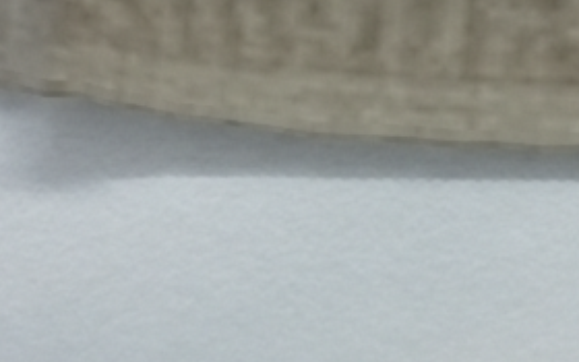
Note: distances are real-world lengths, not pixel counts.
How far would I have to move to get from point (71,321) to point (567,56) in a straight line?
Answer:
Roughly 82 millimeters.
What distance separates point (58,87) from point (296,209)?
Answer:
Roughly 39 millimeters.
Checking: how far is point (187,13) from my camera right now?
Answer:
Roughly 340 millimeters.
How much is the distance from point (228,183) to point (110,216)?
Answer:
Roughly 18 millimeters.
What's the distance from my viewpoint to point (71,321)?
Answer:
Roughly 342 millimeters.
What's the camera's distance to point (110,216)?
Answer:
Roughly 347 millimeters.
